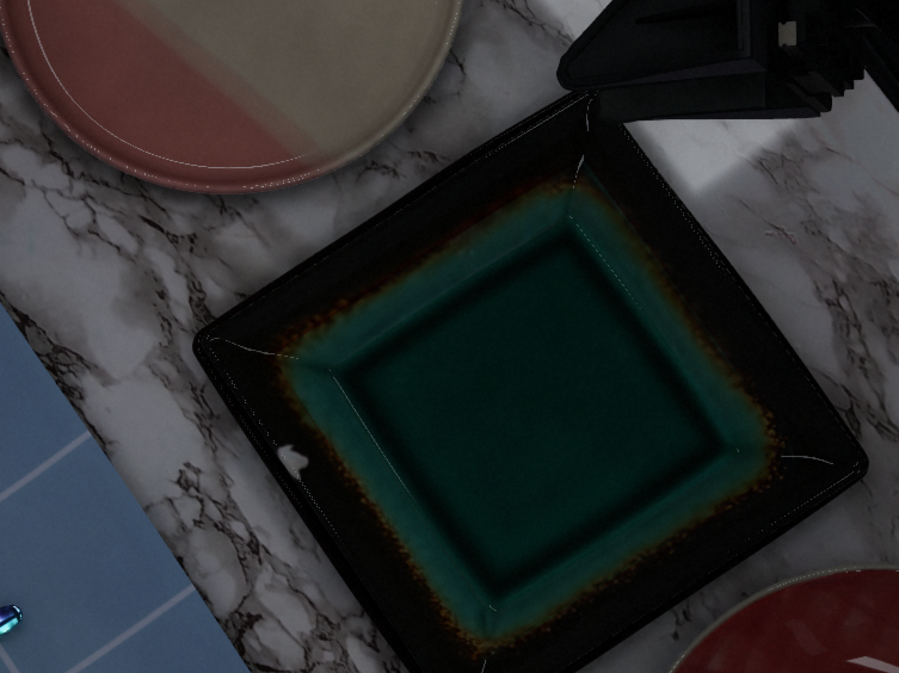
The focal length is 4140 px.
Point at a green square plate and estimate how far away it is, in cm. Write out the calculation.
Position in the image: (481, 487)
Edges: (332, 538), (730, 273)
Size in the image = √((730 − 332)² + (538 − 273)²) = 478 px
Actual size ≈ 20.7 cm
Distance from the camera = focal length × actual size ÷ size in the image = 4140 × 20.7 ÷ 478 = 179.3 cm
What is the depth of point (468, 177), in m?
1.804
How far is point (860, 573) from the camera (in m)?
1.730
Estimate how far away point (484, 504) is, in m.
1.778
